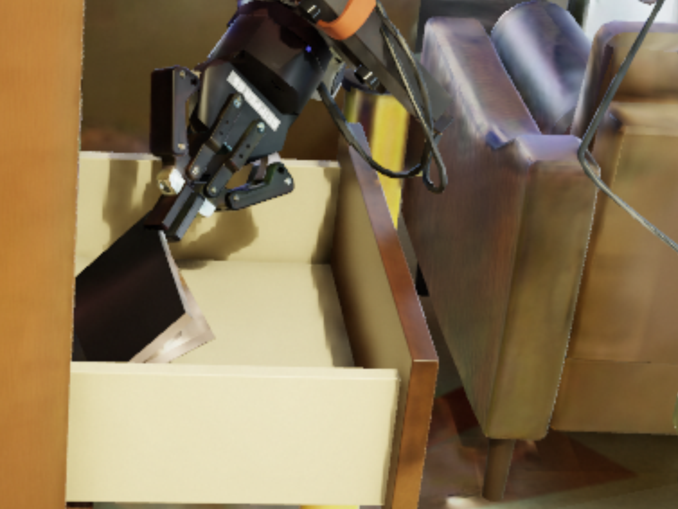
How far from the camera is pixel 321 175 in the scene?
1286mm

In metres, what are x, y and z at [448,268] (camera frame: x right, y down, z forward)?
(0.184, 0.024, 2.914)

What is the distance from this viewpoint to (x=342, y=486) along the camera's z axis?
104.7 centimetres

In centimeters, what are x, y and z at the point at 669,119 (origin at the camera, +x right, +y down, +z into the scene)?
(46.8, -19.1, 246.4)

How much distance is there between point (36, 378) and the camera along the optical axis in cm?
95.6

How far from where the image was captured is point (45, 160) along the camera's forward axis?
898mm

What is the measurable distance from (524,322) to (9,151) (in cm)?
171.9

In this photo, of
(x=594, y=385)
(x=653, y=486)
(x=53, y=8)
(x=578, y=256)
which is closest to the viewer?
(x=53, y=8)

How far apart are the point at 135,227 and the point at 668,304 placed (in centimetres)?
155.7

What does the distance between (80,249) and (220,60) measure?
0.684 feet

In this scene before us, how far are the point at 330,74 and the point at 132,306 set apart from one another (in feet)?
0.833

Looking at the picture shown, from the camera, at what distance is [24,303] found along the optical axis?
0.934 metres

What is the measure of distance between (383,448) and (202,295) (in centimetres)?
26.5

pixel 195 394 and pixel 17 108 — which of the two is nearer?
pixel 17 108

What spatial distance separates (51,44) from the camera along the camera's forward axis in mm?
870

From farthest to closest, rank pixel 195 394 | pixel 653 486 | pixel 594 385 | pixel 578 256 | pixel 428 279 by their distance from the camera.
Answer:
1. pixel 428 279
2. pixel 653 486
3. pixel 594 385
4. pixel 578 256
5. pixel 195 394

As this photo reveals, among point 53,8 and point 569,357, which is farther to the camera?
point 569,357

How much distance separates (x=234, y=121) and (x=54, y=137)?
0.284 metres

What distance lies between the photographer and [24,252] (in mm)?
921

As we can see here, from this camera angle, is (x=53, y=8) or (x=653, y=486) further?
(x=653, y=486)

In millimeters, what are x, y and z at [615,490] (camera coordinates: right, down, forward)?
(454, 386, 2857)

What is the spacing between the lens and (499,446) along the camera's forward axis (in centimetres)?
273.8

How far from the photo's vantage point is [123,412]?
100.6cm
